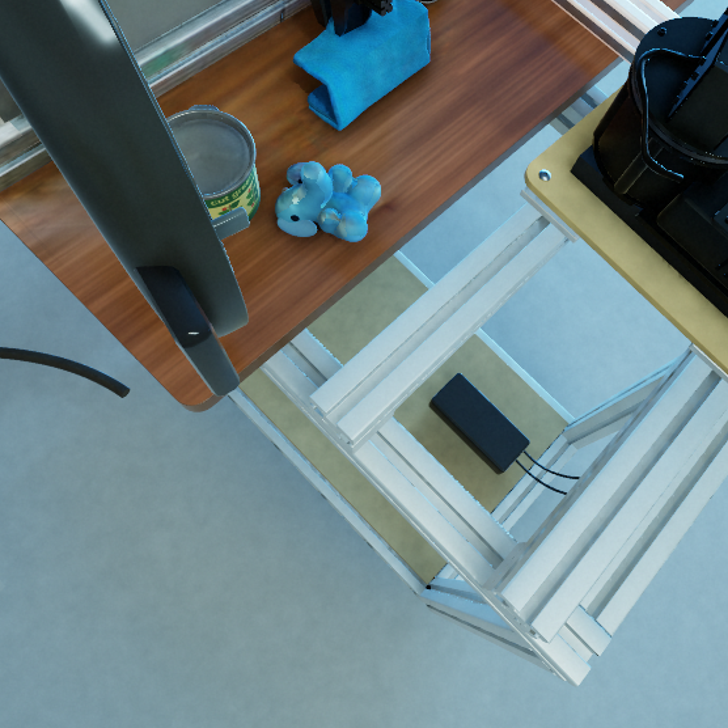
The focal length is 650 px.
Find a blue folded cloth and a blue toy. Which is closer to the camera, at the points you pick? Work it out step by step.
Blue folded cloth: pixel (393, 53), depth ≈ 48.5 cm
Blue toy: pixel (345, 195), depth ≈ 43.9 cm
Compare the depths: 43.9 < 48.5
Closer to the camera: blue toy
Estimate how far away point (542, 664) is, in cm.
44.4
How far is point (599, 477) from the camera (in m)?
0.391
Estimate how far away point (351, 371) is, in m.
0.389
